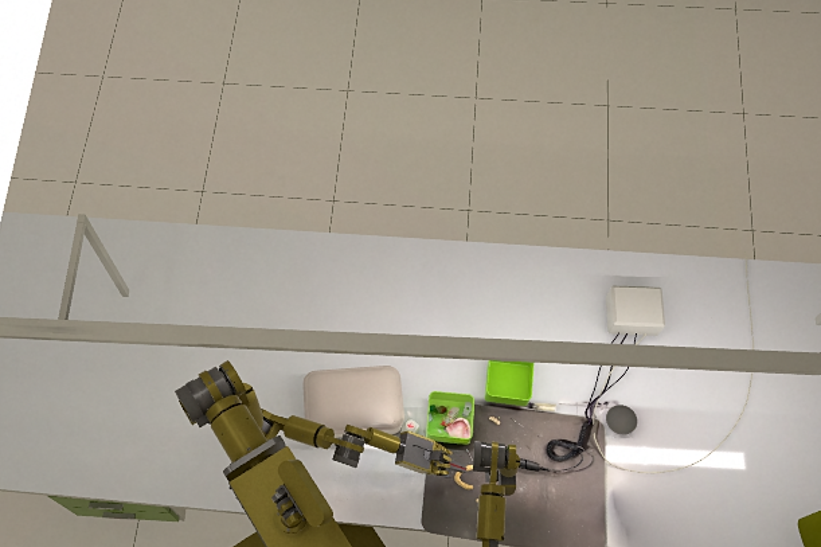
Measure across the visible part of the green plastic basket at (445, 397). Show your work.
Physical size ~ 14.8 cm
Edge pixels: (448, 442), (452, 392)
Size in the image = sqrt((452 - 448)**2 + (442 - 392)**2) = 50 px
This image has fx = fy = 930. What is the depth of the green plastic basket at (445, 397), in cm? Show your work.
Distance = focal length * physical size / size in the image = 930 * 14.8 / 50 = 275.3 cm
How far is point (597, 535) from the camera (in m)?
2.600
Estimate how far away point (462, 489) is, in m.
2.676
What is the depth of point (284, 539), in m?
2.094
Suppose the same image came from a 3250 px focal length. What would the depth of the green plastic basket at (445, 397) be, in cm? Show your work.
Distance = focal length * physical size / size in the image = 3250 * 14.8 / 50 = 962.0 cm
